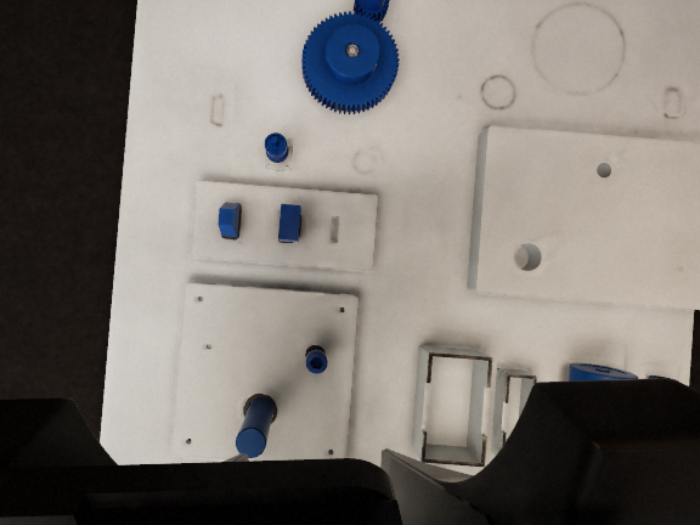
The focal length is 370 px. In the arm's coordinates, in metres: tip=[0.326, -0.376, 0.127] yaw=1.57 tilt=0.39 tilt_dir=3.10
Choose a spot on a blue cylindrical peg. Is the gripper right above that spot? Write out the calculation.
Blue cylindrical peg: pixel (252, 444)
Where the gripper would land: (311, 387)
Error right in the picture ≈ -0.032 m
Error up in the picture ≈ -0.015 m
Picture right, in the arm's axes = (cos(yaw), sin(yaw)) = (cos(1.57), sin(1.57)) = (0.001, 1.000)
Picture up, in the arm's axes = (-sin(yaw), cos(yaw)) = (-1.000, 0.001)
Move = error right × picture right + error up × picture up = -0.032 × (0.001, 1.000) + (-0.015) × (-1.000, 0.001) = (0.015, -0.032) m
Goal = tip + move = (0.326, -0.376) + (0.015, -0.032) = (0.341, -0.408) m
Distance to move = √(0.015² + (-0.032)²) = 0.035 m
Lined up (within 0.02 m)? 0.035 ≥ 0.02, so no
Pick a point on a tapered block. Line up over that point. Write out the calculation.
Tapered block: pixel (230, 225)
Where the gripper would land: (311, 387)
Error right in the picture ≈ -0.045 m
Error up in the picture ≈ 0.102 m
Picture right, in the arm's axes = (cos(yaw), sin(yaw)) = (cos(1.57), sin(1.57)) = (0.001, 1.000)
Picture up, in the arm's axes = (-sin(yaw), cos(yaw)) = (-1.000, 0.001)
Move = error right × picture right + error up × picture up = -0.045 × (0.001, 1.000) + 0.102 × (-1.000, 0.001) = (-0.102, -0.045) m
Goal = tip + move = (0.326, -0.376) + (-0.102, -0.045) = (0.224, -0.421) m
Distance to move = √((-0.102)² + (-0.045)²) = 0.111 m
Already lined up (within 0.02 m)? 0.111 ≥ 0.02, so no
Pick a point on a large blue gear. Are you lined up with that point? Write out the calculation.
Large blue gear: pixel (326, 71)
Where the gripper would land: (311, 387)
Error right in the picture ≈ 0.015 m
Error up in the picture ≈ 0.200 m
Picture right, in the arm's axes = (cos(yaw), sin(yaw)) = (cos(1.57), sin(1.57)) = (0.001, 1.000)
Picture up, in the arm's axes = (-sin(yaw), cos(yaw)) = (-1.000, 0.001)
Move = error right × picture right + error up × picture up = 0.015 × (0.001, 1.000) + 0.200 × (-1.000, 0.001) = (-0.200, 0.015) m
Goal = tip + move = (0.326, -0.376) + (-0.200, 0.015) = (0.126, -0.361) m
Distance to move = √((-0.200)² + 0.015²) = 0.201 m
Lined up (within 0.02 m)? 0.201 ≥ 0.02, so no
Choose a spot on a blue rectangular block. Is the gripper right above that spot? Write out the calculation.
Blue rectangular block: pixel (286, 219)
Where the gripper would land: (311, 387)
Error right in the picture ≈ -0.012 m
Error up in the picture ≈ 0.105 m
Picture right, in the arm's axes = (cos(yaw), sin(yaw)) = (cos(1.57), sin(1.57)) = (0.001, 1.000)
Picture up, in the arm's axes = (-sin(yaw), cos(yaw)) = (-1.000, 0.001)
Move = error right × picture right + error up × picture up = -0.012 × (0.001, 1.000) + 0.105 × (-1.000, 0.001) = (-0.105, -0.012) m
Goal = tip + move = (0.326, -0.376) + (-0.105, -0.012) = (0.221, -0.388) m
Distance to move = √((-0.105)² + (-0.012)²) = 0.106 m
Lined up (within 0.02 m)? 0.106 ≥ 0.02, so no
